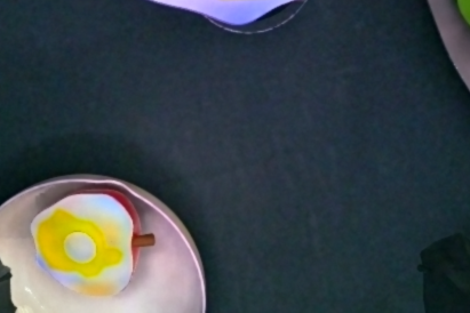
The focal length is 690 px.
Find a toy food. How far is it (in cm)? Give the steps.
Pixel: (102, 221)
Edges: (54, 202), (131, 279)
Apparent size = √((131 − 54)² + (279 − 202)²) = 109 px
True size ≈ 5.1 cm
Depth = focal length × true size / apparent size = 690 × 5.1 / 109 = 32.3 cm
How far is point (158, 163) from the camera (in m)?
0.343
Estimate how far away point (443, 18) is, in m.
0.307
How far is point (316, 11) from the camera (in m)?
0.322
